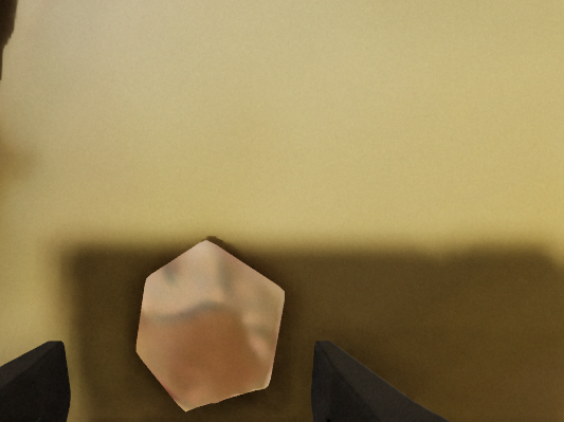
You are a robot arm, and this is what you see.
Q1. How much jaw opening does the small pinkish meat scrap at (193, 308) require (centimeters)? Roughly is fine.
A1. 3 cm

